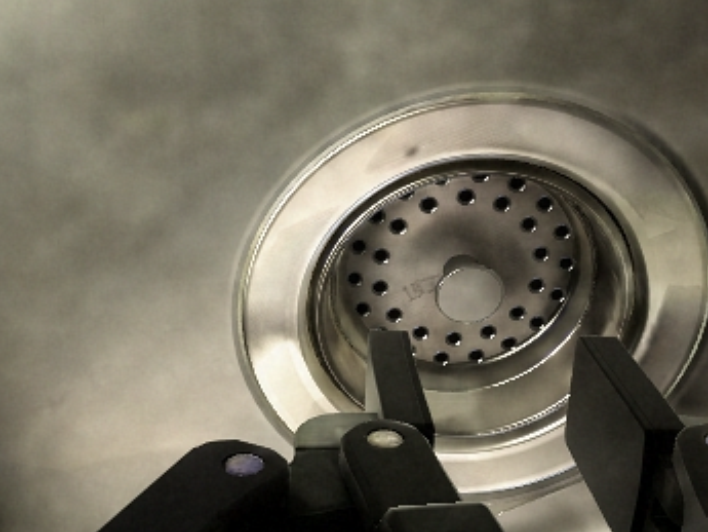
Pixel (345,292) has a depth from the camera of 267 millimeters.
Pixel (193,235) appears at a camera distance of 227 millimeters.
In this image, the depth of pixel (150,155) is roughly 217 millimeters.
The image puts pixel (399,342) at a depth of 160 millimeters.
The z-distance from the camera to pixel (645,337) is 249 millimeters.
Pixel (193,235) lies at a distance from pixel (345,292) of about 55 millimeters.
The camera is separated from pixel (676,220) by 232 millimeters.
